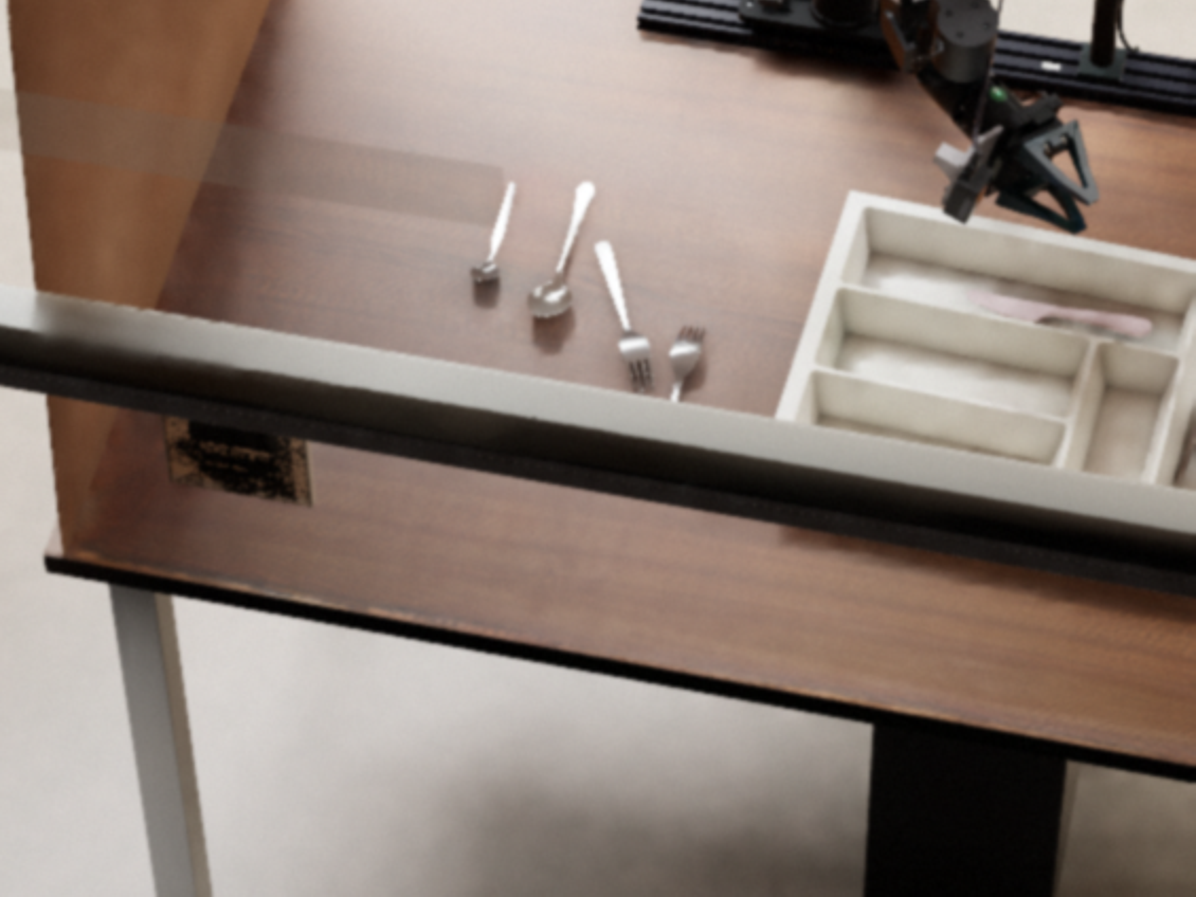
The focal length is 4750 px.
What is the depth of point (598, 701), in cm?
503.7
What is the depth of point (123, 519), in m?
4.282
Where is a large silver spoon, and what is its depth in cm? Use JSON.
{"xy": [542, 303], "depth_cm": 442.7}
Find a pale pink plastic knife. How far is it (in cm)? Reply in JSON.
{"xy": [998, 303], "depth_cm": 441.3}
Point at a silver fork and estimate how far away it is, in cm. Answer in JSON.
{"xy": [640, 345], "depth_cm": 437.7}
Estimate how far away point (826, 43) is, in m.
4.615
